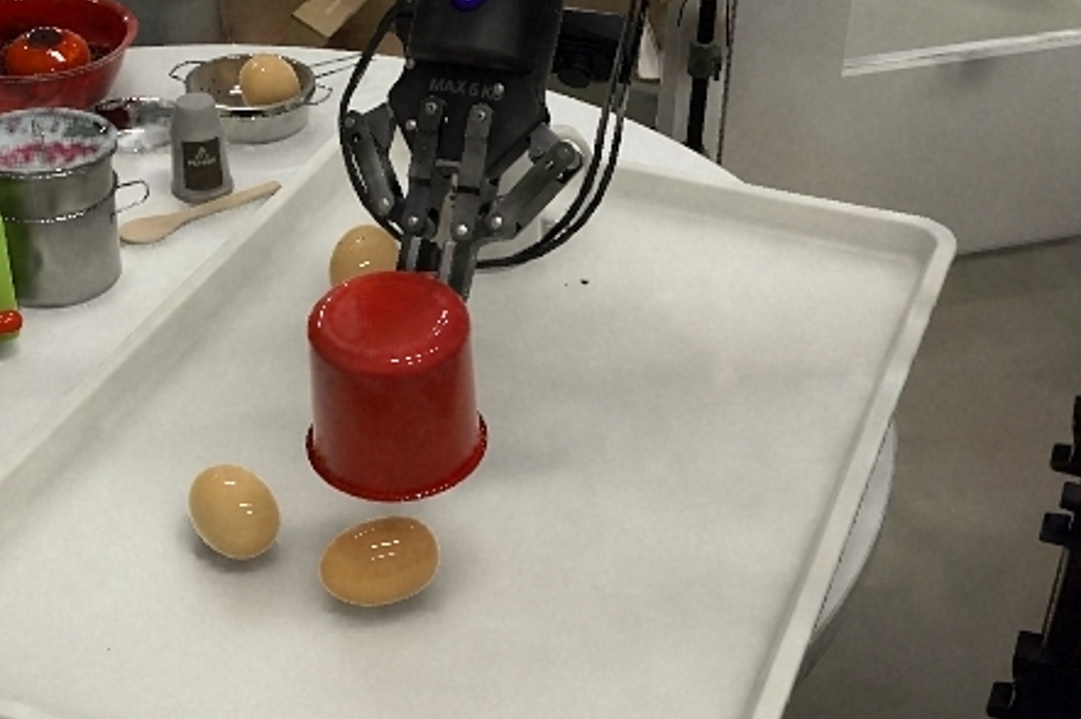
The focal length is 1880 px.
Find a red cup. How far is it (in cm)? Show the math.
Position in the image: (421, 385)
Edge pixels: (396, 271), (396, 503)
Size in pixels = 503 - 271 = 232 px
Actual size ~ 11.4 cm
Depth = focal length * actual size / size in pixels = 1880 * 11.4 / 232 = 92.4 cm
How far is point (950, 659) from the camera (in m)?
2.03
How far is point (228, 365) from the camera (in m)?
1.16
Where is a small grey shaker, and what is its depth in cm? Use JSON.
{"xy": [206, 162], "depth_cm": 132.4}
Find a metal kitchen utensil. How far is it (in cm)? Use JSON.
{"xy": [275, 128], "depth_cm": 140.7}
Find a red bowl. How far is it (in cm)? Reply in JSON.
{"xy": [79, 91], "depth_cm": 141.3}
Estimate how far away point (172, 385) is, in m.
1.15
